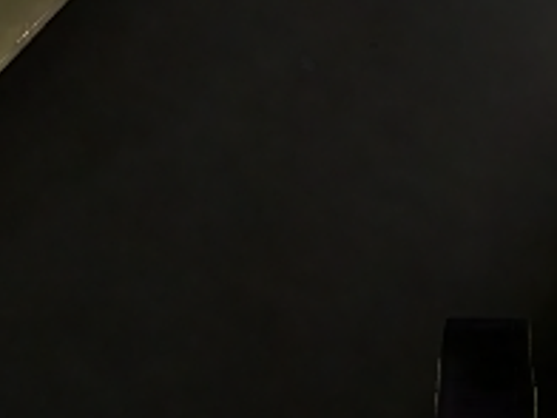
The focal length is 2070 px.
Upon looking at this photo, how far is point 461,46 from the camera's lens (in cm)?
20.4

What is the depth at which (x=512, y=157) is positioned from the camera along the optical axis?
20.5cm

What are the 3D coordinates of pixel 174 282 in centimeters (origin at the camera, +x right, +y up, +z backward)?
(-1.0, -0.7, -20.8)

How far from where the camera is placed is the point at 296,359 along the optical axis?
0.208 m

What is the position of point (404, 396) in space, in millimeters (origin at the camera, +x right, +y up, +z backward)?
(13, -19, -207)

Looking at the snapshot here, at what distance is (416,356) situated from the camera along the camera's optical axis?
0.678 ft

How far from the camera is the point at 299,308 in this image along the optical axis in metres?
0.207

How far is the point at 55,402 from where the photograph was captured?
209mm

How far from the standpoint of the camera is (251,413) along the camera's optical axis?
8.20 inches

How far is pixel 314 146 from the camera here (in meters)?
0.206

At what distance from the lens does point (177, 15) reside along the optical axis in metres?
0.206
